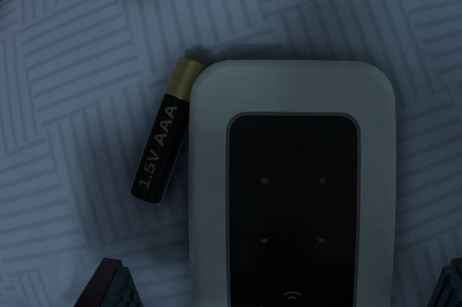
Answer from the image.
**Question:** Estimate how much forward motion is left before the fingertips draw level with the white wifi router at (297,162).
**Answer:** 1.6cm.

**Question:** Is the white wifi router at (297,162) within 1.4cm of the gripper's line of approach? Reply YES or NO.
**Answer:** NO.

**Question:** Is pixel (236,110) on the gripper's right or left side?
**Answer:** Left.

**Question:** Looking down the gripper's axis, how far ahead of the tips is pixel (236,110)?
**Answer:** 2.3cm.

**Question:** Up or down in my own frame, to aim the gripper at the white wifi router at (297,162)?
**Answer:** Up.

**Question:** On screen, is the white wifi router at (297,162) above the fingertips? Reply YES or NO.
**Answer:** YES.

